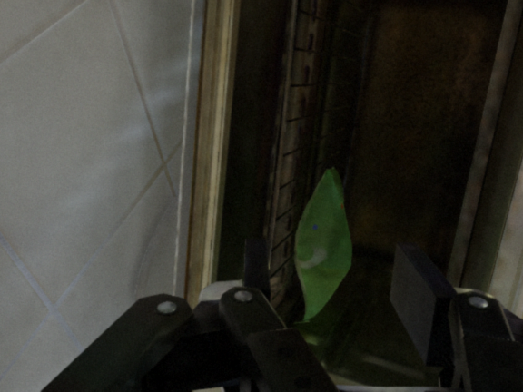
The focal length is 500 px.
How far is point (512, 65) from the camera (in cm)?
39.7
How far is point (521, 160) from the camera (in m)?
0.227
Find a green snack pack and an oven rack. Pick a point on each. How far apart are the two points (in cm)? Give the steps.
Green snack pack: at (333, 258), depth ≈ 32.0 cm
Oven rack: at (278, 173), depth ≈ 28.7 cm
Offset in the image plane ≈ 6.5 cm
Depth offset = 32.0 - 28.7 = 3.3 cm
Straight-line distance = sqrt(offset in the image plane^2 + depth offset^2) = sqrt(6.5^2 + 3.3^2) = 7.3 cm
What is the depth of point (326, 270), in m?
0.320
